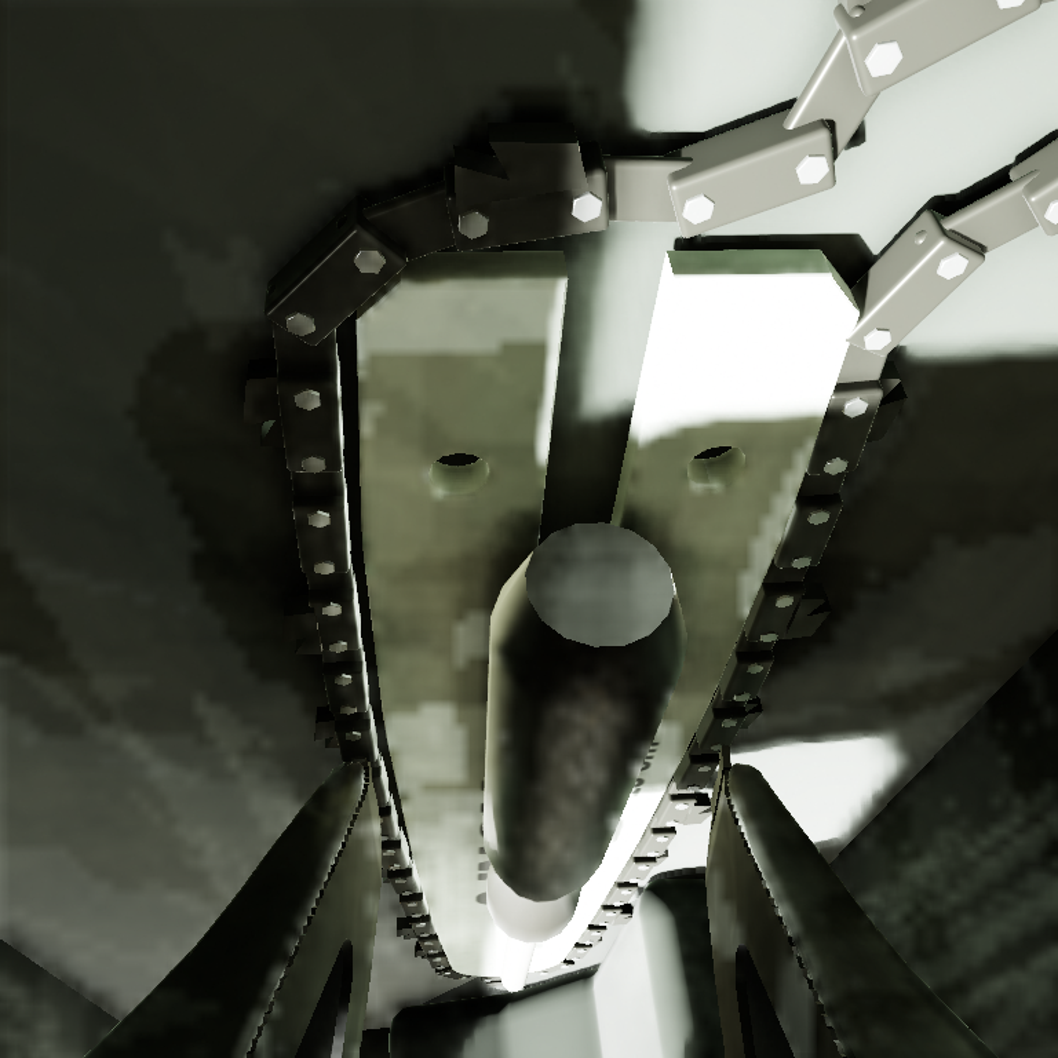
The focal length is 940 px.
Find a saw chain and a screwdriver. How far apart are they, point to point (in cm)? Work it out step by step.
Saw chain: at (533, 196), depth ≈ 5.2 cm
Screwdriver: at (572, 652), depth ≈ 6.7 cm
Gap across the image ≈ 2.8 cm
Depth gap = 6.7 - 5.2 = 1.5 cm
Total distance = √(gap across the image² + depth gap²) = √(2.8² + 1.5²) = 3.2 cm
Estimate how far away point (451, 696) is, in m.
0.099
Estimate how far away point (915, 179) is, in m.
0.059
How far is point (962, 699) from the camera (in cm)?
12.3
